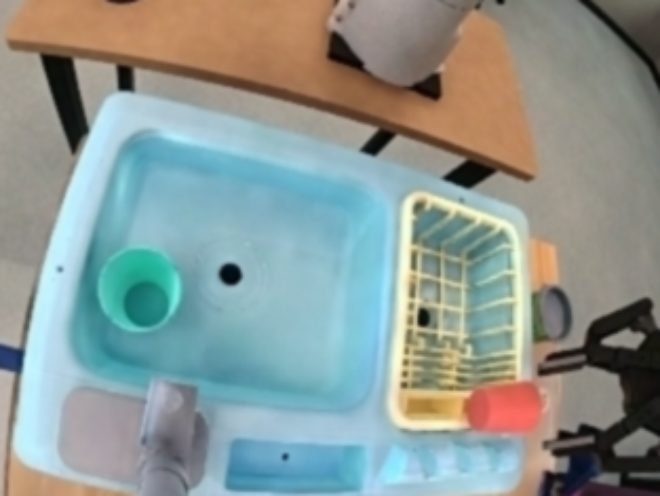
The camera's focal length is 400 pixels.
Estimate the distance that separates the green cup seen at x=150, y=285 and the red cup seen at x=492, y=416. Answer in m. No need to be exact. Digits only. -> 0.26
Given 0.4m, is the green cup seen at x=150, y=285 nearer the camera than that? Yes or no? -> yes
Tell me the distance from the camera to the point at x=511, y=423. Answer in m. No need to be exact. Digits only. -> 0.25
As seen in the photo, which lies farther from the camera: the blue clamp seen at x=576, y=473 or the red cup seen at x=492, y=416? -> blue clamp
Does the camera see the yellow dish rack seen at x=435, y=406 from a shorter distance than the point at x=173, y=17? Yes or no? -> yes
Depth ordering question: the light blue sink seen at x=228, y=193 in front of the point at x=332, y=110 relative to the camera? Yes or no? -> yes
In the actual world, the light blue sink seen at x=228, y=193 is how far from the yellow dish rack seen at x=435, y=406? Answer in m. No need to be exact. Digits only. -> 0.25
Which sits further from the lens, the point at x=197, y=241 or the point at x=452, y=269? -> point at x=452, y=269
